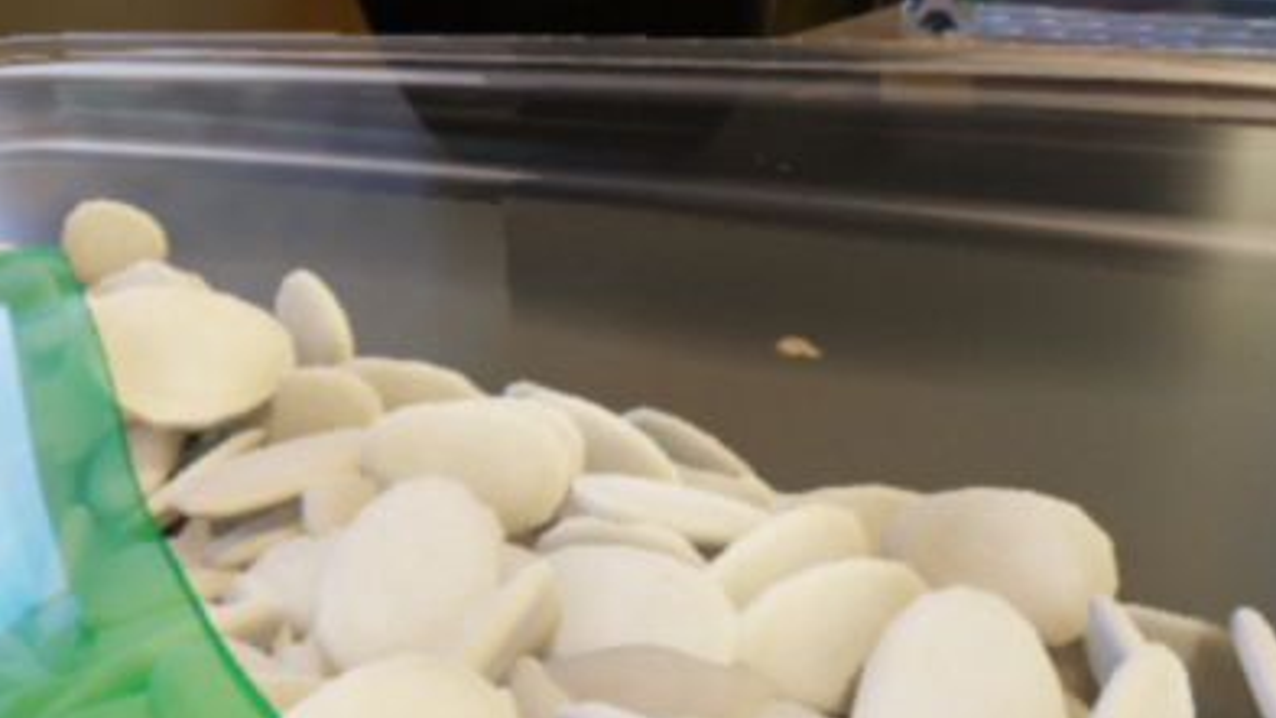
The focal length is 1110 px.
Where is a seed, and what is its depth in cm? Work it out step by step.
Location: (634, 670)
Edges: (545, 662), (766, 703)
Size in the image = √((766 − 545)² + (703 − 662)²) = 225 px
Actual size ≈ 1.4 cm
Distance = focal length × actual size / size in the image = 1110 × 1.4 / 225 = 6.9 cm
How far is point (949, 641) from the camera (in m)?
0.067
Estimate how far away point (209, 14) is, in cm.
129.1
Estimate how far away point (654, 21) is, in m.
0.241
